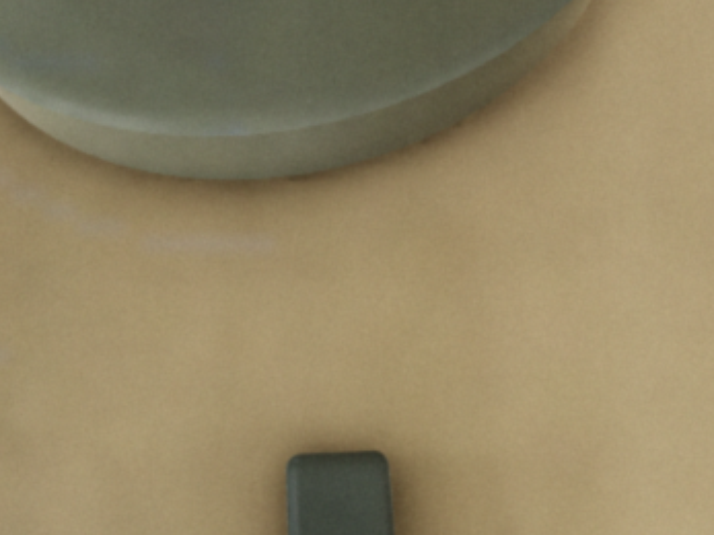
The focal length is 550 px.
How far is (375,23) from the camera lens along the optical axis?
125 millimetres

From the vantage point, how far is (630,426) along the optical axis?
124 millimetres

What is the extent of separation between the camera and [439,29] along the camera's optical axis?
0.409 ft

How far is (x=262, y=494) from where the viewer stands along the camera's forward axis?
0.383ft

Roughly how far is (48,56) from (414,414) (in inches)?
4.58

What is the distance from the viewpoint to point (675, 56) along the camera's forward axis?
15.7 centimetres

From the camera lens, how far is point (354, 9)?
126mm

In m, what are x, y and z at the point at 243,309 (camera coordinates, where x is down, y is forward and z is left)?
(0.011, 0.131, 0.029)

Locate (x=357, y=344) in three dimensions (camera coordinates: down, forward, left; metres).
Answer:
(0.019, 0.129, 0.002)

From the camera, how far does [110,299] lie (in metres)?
0.131

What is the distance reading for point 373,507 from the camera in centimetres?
10.0

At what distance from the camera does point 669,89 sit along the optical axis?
153mm

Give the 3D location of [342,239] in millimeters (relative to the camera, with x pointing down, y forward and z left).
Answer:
(-6, 138, 5)
